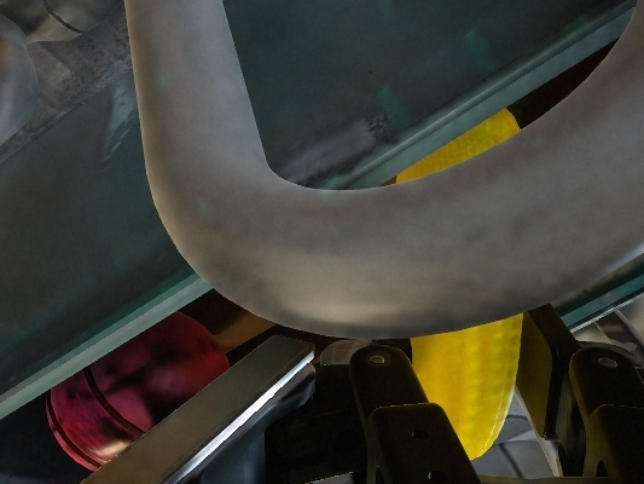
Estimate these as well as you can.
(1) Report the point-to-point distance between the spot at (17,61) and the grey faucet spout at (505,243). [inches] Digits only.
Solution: 6.0
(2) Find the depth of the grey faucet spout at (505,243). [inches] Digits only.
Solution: 2.6
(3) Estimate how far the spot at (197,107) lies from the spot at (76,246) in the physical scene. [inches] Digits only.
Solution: 3.2
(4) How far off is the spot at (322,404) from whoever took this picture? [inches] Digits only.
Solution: 4.7
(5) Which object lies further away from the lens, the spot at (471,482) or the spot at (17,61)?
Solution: spot at (17,61)
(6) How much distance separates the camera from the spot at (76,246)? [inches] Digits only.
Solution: 6.6
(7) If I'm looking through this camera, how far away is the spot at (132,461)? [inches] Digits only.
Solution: 3.5
